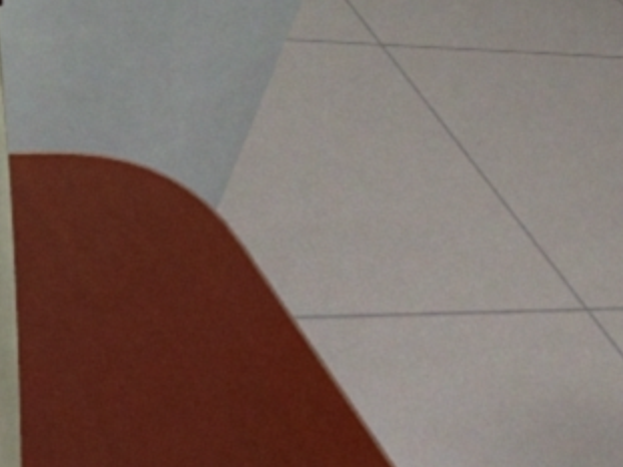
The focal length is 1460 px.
**Checking: how far is the spot at <309, 359> from my camera right now?**
469 mm

**I need to know: is the spot at <179, 241> over 300 mm from the camera? Write 1 for yes and 0 for no.**
1

**What's the depth of the spot at <277, 445> in this frame?**
432 mm

**Guess how far the spot at <399, 255> is from the lens.**
1910 mm

**i need the depth for the spot at <287, 271>**
1798 mm

**Please give distance of the spot at <399, 255> from the spot at <287, 271>.**
179 mm

